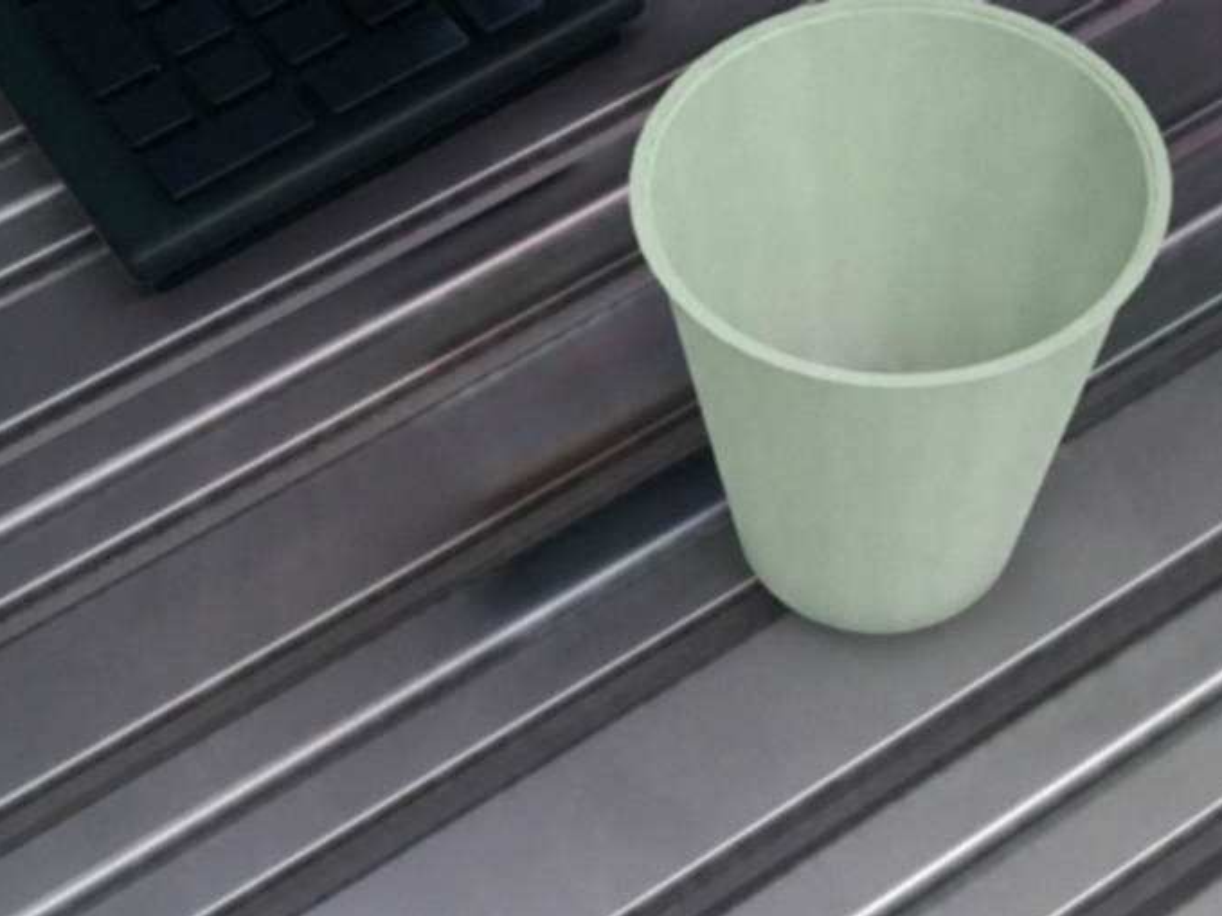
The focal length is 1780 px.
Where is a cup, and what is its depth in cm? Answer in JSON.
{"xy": [938, 249], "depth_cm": 31.5}
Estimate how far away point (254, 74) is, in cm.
38.9
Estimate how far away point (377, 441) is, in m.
0.356
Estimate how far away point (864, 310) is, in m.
0.329
